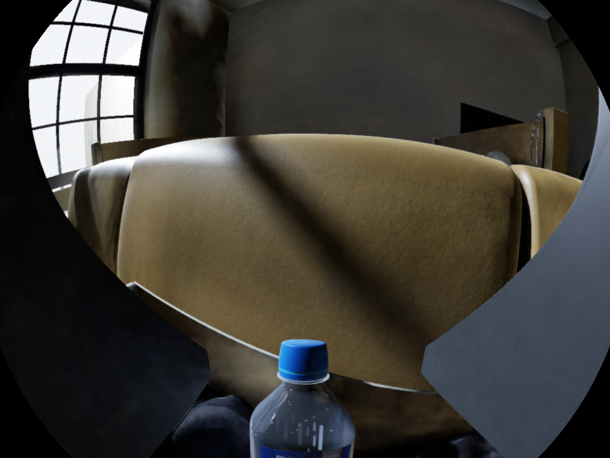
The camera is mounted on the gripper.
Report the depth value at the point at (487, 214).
~5.9 inches
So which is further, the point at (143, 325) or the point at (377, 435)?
the point at (377, 435)
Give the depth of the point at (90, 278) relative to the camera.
~0.9 inches
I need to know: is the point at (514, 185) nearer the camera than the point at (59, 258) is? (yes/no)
no
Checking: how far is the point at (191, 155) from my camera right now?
~10.0 inches
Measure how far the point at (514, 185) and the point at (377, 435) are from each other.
~10.4 inches
